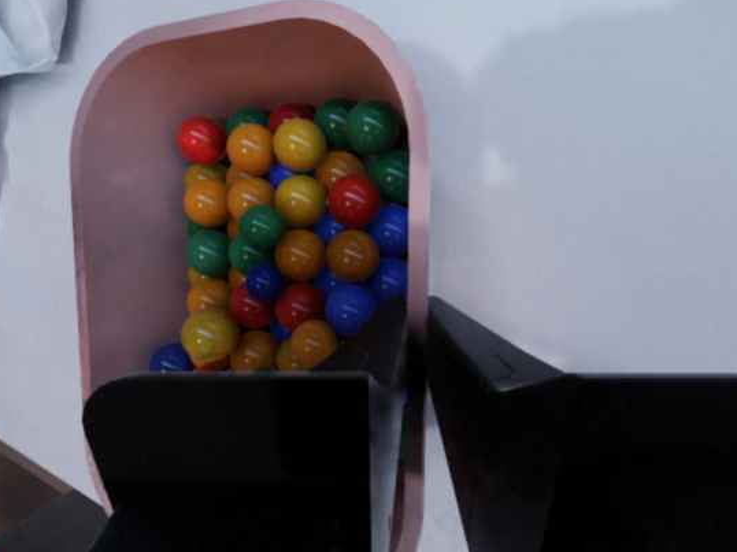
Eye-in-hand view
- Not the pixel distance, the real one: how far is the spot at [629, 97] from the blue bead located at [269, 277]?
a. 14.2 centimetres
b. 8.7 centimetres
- a
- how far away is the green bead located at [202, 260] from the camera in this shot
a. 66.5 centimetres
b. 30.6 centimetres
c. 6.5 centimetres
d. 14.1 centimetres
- d
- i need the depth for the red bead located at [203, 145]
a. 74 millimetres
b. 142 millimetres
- b
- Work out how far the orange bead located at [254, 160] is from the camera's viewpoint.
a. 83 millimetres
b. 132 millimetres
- b
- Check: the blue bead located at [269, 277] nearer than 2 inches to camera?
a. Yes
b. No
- b
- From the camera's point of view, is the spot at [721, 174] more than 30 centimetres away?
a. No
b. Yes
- a
